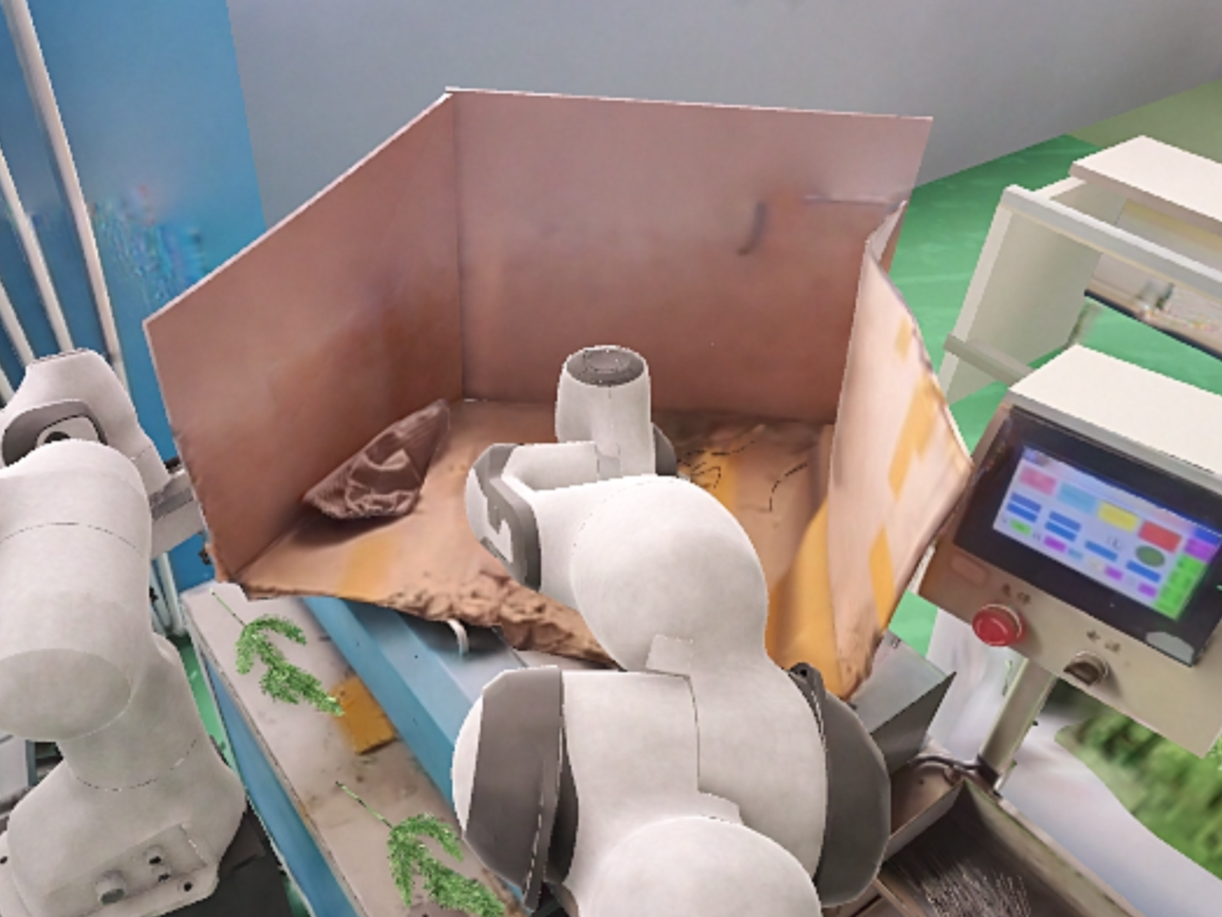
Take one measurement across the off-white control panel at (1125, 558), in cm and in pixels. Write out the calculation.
Real size ≈ 26.3 cm
Edges: (1062, 678), (1213, 394)
Size in the image = √((1213 − 1062)² + (678 − 394)²) = 322 px
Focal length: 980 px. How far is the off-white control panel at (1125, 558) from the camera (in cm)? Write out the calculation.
Distance from the camera = focal length × real size ÷ size in the image = 980 × 26.3 ÷ 322 = 80.0 cm
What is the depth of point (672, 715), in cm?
46.4
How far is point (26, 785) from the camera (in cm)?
127.1
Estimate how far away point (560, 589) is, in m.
0.645
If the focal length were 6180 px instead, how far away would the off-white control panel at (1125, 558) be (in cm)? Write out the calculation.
Distance from the camera = focal length × real size ÷ size in the image = 6180 × 26.3 ÷ 322 = 504.8 cm
